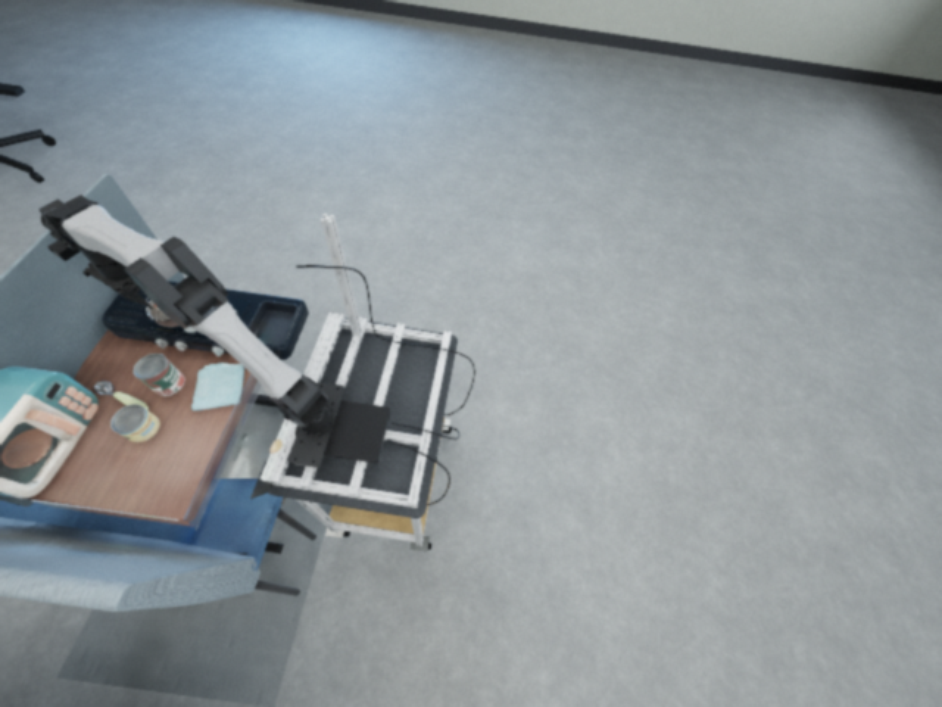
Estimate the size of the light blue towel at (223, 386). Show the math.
Actual size ≈ 10.7 cm
Edge pixels: (196, 386), (242, 386)
Apparent size = 242 - 196 = 46 px
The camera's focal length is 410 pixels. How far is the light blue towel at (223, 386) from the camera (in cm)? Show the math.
Distance from the camera = focal length × actual size / apparent size = 410 × 10.7 / 46 = 95.4 cm
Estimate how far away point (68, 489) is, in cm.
84.2
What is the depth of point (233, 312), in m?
0.740
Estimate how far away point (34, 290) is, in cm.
87.0
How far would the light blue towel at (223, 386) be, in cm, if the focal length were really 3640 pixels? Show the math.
Distance from the camera = focal length × actual size / apparent size = 3640 × 10.7 / 46 = 846.7 cm
